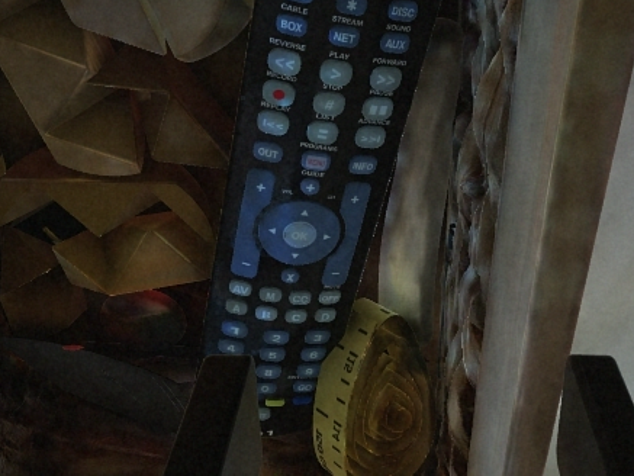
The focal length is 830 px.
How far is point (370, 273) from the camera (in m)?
0.313
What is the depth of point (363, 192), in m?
0.251
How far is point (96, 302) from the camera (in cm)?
31.8
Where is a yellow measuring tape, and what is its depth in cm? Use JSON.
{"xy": [361, 372], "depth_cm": 29.0}
